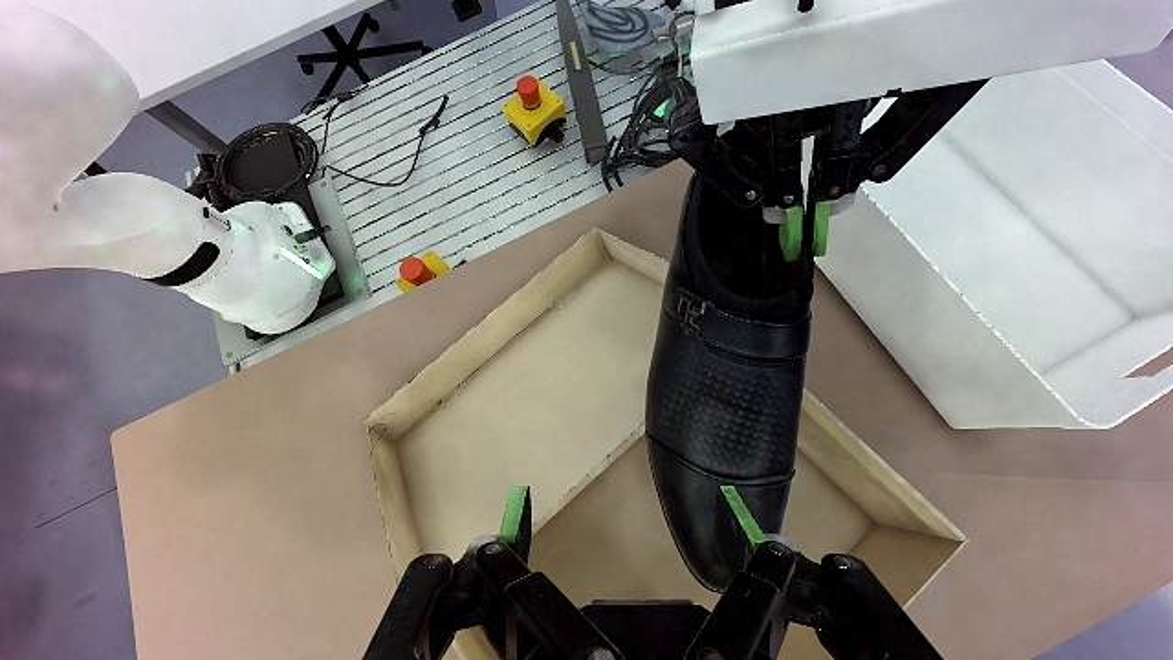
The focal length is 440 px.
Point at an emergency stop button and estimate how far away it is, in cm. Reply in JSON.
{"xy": [528, 109], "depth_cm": 68.6}
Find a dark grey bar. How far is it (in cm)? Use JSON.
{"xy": [594, 127], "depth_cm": 67.8}
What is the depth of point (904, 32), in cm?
8.4
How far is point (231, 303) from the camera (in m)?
0.584
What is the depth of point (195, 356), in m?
1.576
